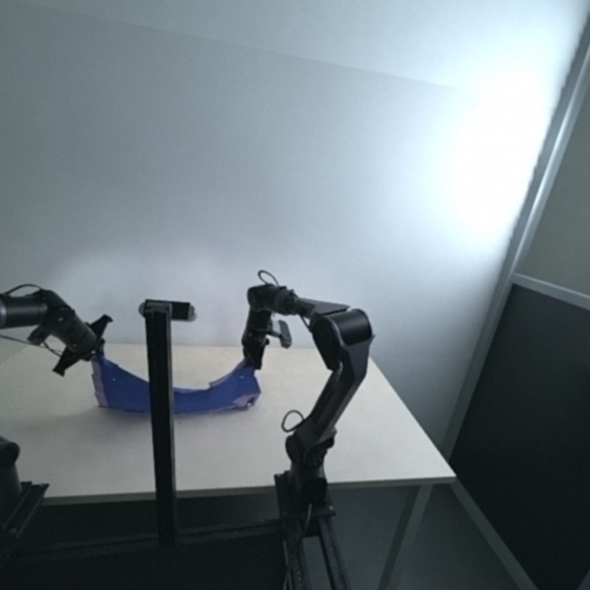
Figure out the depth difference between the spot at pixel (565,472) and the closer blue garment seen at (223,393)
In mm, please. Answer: 223
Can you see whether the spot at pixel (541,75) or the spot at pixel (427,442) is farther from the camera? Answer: spot at pixel (541,75)
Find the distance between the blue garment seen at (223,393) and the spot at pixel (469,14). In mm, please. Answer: 1510
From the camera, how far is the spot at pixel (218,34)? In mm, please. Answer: 1014
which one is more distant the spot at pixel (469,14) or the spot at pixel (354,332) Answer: spot at pixel (469,14)
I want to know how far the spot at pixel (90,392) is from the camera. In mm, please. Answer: 977
